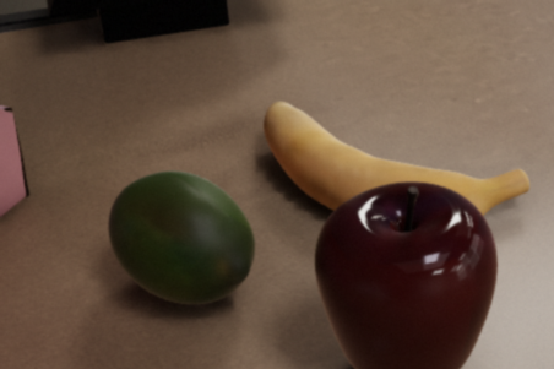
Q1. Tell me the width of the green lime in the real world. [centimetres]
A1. 7.1 cm

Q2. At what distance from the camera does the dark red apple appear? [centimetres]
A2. 48.1 cm

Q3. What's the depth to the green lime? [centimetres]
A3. 55.0 cm

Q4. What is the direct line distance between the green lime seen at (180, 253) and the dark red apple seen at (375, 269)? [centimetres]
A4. 11.1 cm

